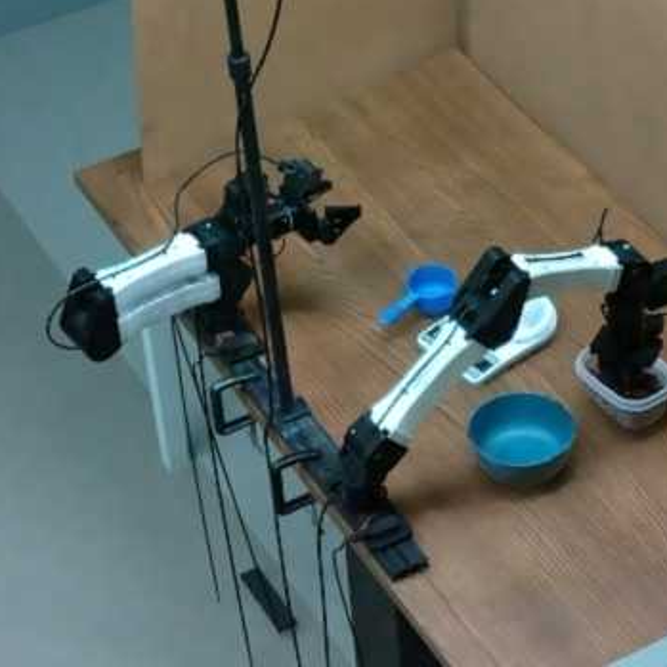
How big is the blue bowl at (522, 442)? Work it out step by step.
Physical span ~ 16.1 cm
Edges: (470, 438), (573, 438)
Span in the image = 573 - 470 = 103 px
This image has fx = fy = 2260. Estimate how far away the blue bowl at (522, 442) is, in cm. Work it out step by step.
Distance from the camera = focal length * physical span / span in the image = 2260 * 16.1 / 103 = 353.3 cm
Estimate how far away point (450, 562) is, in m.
3.384
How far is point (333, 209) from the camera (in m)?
3.737
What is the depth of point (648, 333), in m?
3.568
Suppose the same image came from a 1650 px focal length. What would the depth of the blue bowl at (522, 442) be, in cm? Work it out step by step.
Distance from the camera = focal length * physical span / span in the image = 1650 * 16.1 / 103 = 257.9 cm
